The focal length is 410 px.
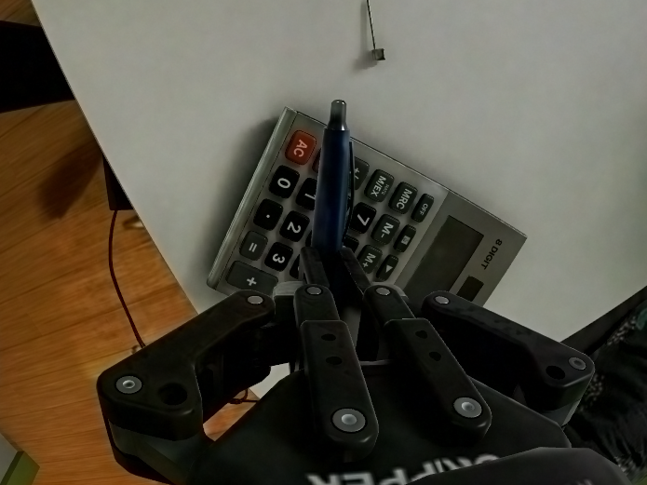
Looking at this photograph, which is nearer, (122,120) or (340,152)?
(340,152)

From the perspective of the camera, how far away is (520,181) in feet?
0.73

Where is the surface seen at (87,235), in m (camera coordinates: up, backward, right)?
(0.011, -0.937, -0.604)

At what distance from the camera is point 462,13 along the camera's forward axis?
0.18m

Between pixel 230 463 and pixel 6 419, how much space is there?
176.2 centimetres

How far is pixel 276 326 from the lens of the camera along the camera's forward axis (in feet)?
0.38

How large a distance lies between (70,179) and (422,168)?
0.95 metres

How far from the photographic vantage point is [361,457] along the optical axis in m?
0.07

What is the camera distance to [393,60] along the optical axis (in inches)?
7.41

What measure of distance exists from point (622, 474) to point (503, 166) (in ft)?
0.65

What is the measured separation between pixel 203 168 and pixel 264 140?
0.03 metres

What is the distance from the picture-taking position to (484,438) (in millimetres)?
76

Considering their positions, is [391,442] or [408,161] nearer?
[391,442]

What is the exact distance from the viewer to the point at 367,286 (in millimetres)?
138

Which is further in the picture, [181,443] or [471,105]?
[471,105]

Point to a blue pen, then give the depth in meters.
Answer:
(333,226), 0.159 meters

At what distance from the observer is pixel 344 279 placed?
0.15 metres

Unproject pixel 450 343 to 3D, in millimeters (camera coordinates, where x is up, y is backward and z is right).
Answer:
(-35, -136, 44)
